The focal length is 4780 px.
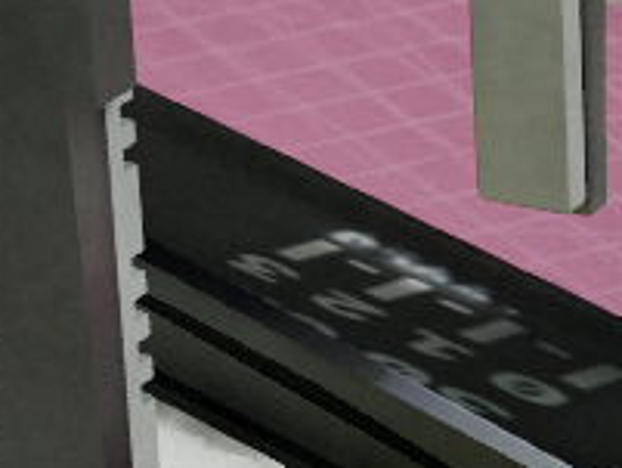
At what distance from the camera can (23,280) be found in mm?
407

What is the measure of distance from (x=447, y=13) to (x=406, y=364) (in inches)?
4.29

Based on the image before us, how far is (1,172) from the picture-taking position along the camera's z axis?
15.87 inches

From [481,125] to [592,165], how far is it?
0.47 inches

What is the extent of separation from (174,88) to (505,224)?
0.054 metres

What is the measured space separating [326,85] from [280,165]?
0.103 feet

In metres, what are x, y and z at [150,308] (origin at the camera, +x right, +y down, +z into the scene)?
(-0.018, 0.008, 0.541)

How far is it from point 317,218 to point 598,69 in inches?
4.26

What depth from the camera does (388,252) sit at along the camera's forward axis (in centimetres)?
57.4

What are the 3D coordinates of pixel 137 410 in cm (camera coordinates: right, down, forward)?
(-1.5, 1.5, 41.4)

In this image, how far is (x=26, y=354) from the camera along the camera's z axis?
410mm

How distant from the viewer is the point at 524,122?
1.567 feet

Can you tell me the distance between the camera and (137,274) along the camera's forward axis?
410 millimetres

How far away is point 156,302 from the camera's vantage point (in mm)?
539

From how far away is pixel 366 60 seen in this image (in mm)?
631

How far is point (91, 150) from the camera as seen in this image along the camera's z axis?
1.315 feet

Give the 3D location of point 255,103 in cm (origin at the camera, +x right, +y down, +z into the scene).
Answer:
(-0.7, -1.7, 61.6)
